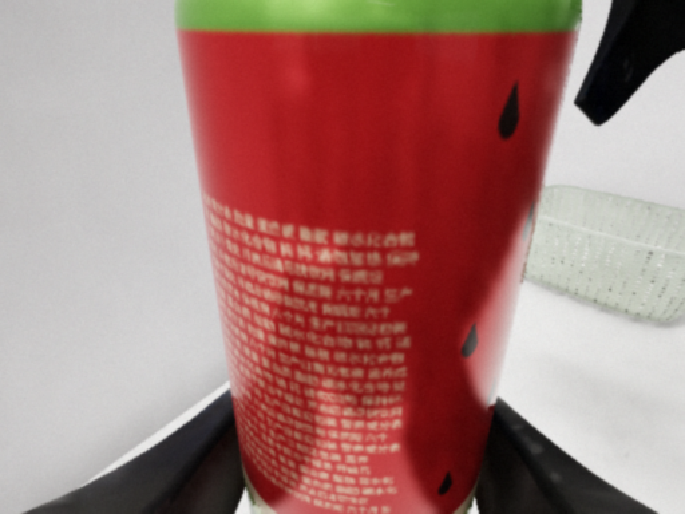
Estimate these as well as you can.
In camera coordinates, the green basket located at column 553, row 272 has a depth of 53 cm.
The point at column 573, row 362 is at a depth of 43 cm.
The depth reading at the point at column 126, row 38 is 25 cm.
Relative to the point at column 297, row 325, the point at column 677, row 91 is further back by 50 cm.
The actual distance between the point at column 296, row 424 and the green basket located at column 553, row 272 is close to 53 cm.
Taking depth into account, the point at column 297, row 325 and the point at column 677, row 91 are 70 cm apart.
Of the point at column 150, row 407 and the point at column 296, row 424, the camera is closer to the point at column 296, row 424.
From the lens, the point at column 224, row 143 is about 5 cm away.
